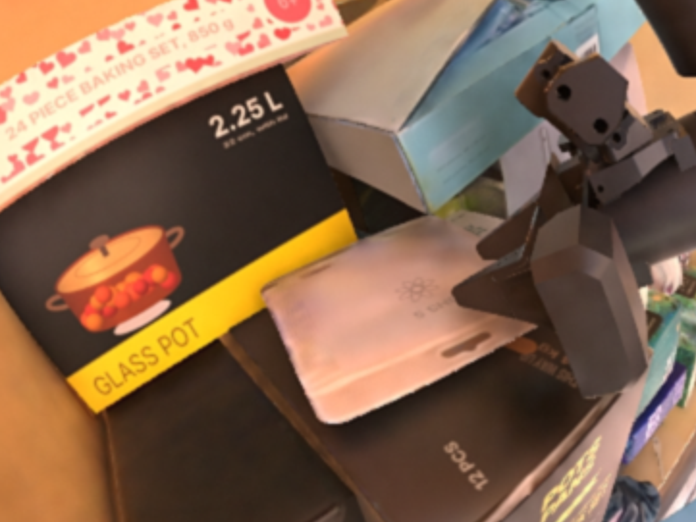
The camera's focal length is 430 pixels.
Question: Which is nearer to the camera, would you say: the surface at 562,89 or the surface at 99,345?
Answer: the surface at 562,89

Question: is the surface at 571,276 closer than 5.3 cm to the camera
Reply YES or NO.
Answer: NO

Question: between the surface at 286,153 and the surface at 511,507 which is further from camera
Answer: the surface at 286,153

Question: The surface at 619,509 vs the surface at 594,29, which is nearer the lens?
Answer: the surface at 594,29

